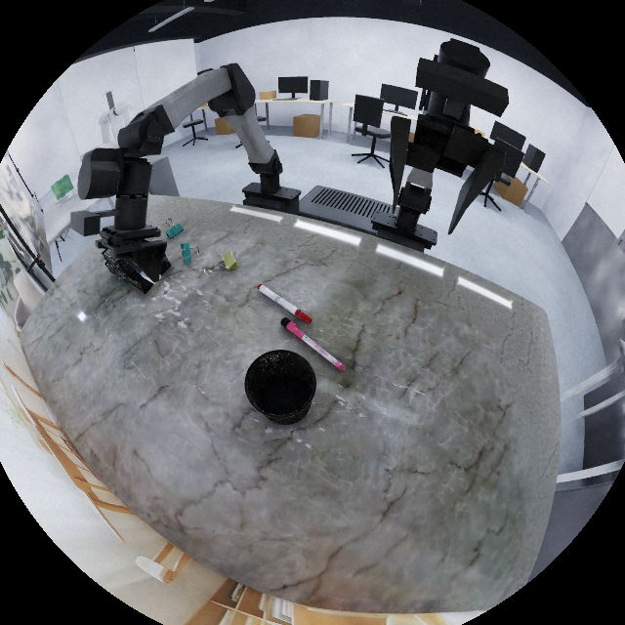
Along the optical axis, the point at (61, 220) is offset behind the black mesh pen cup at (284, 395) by 0.42 meters.
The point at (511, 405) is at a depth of 0.34 meters.
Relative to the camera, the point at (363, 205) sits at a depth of 0.87 meters.
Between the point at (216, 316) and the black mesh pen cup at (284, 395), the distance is 0.21 meters.
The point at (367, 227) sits 0.78 meters from the camera.
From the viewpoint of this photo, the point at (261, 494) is 0.27 meters away.
